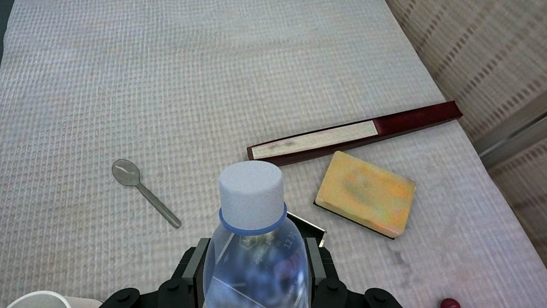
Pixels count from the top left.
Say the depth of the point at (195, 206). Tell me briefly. Around 14.4 inches.
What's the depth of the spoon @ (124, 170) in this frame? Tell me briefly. The spoon @ (124, 170) sits about 15.0 inches away.
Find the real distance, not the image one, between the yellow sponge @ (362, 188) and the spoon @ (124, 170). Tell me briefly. About 12.6 inches.
